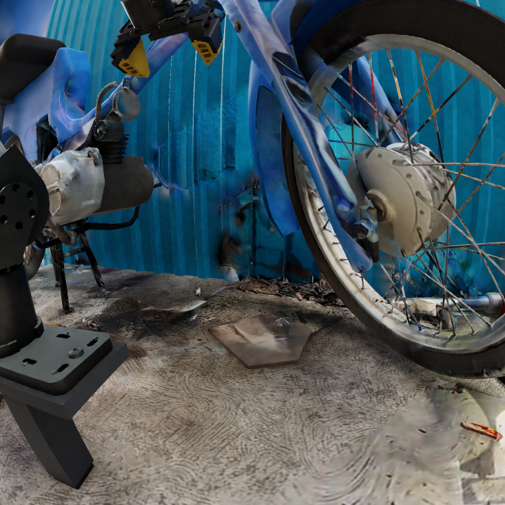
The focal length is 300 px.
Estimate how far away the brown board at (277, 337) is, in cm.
54.3
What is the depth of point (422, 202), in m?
0.294
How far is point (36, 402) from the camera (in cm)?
13.8
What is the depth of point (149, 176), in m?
0.653
